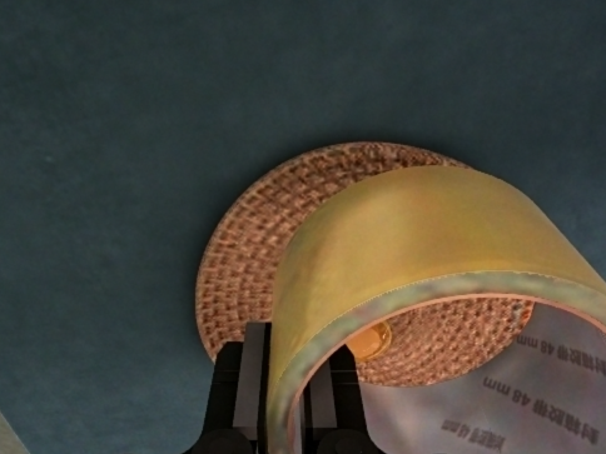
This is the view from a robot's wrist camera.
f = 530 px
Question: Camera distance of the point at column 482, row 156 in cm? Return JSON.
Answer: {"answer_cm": 21.7}

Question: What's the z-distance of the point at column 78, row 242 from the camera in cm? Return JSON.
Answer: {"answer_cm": 23.2}

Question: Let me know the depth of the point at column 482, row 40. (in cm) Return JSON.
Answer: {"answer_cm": 19.5}

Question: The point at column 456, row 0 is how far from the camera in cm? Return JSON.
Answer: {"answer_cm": 18.8}

